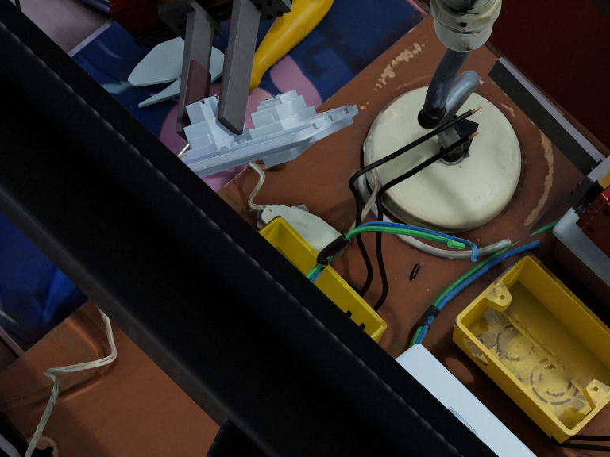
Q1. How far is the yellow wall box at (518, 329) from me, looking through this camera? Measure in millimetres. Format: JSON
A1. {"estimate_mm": 1120}

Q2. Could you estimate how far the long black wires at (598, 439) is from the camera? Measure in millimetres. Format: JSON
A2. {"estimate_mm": 1074}

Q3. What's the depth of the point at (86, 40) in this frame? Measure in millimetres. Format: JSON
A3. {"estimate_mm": 1210}

